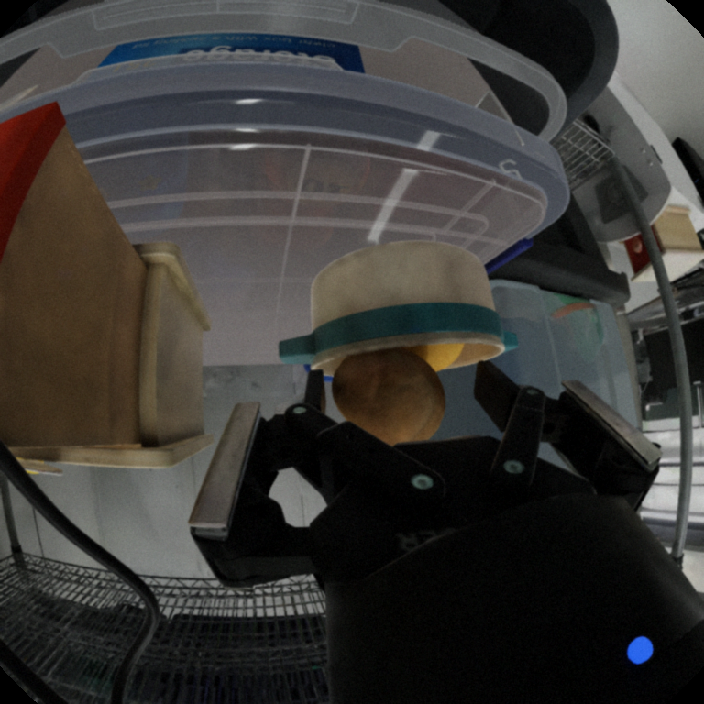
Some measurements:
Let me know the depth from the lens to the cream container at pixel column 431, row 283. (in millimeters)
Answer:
153
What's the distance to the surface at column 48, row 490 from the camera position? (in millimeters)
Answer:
641
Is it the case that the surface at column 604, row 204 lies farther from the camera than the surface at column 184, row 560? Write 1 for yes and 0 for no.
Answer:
0
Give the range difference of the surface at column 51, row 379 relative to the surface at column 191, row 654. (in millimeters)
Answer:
-223
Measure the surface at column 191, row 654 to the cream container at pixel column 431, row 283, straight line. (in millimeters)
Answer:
566
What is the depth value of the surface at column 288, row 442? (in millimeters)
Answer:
112
